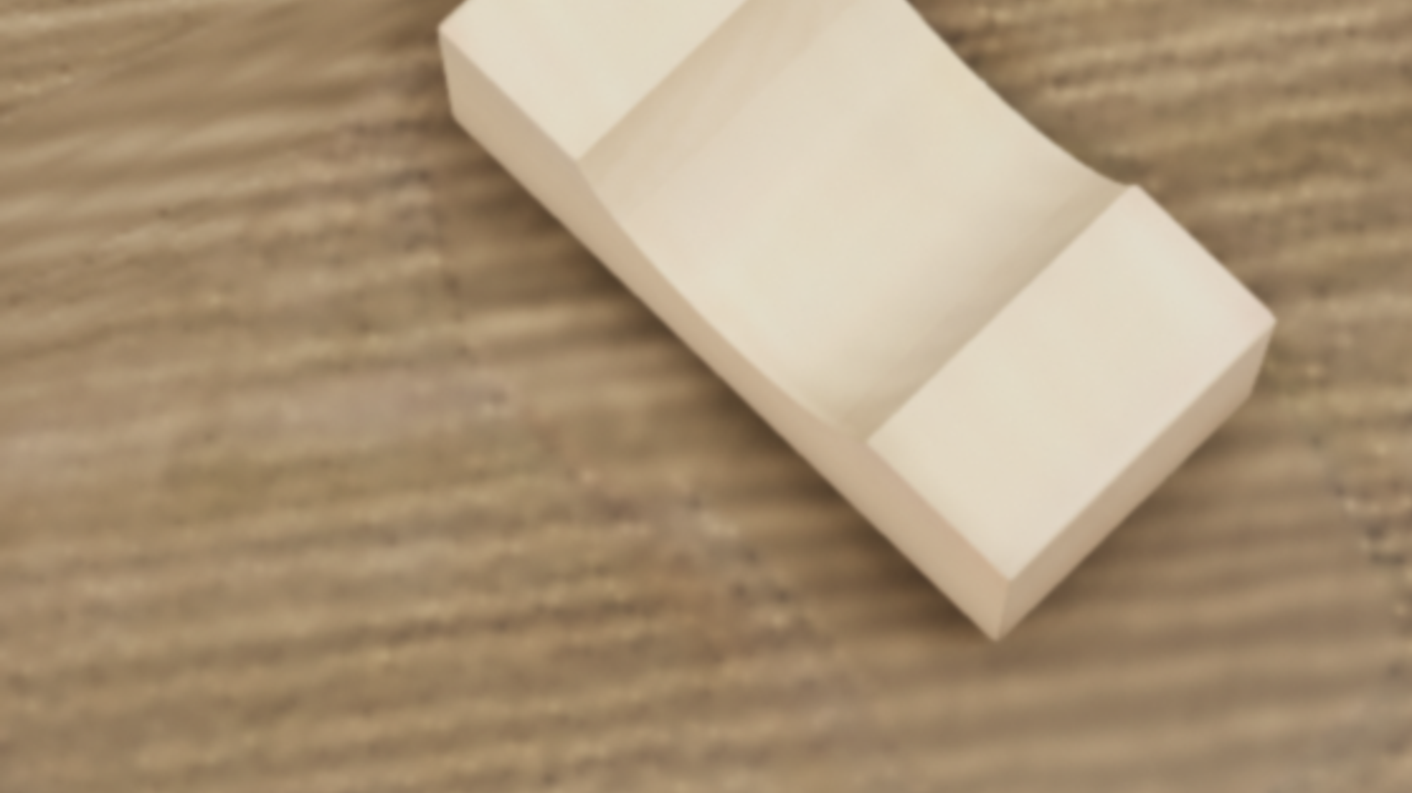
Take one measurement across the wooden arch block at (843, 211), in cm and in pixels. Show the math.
Physical size ~ 3.1 cm
Edges: (702, 357), (975, 76)
Size in the image = sqrt((975 - 702)**2 + (357 - 76)**2) = 392 px
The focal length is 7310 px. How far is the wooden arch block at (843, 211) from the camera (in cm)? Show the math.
Distance = focal length * physical size / size in the image = 7310 * 3.1 / 392 = 57.8 cm
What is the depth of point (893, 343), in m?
0.557
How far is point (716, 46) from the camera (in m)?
0.555
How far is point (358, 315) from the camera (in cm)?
57.9
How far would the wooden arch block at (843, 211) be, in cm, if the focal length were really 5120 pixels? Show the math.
Distance = focal length * physical size / size in the image = 5120 * 3.1 / 392 = 40.5 cm
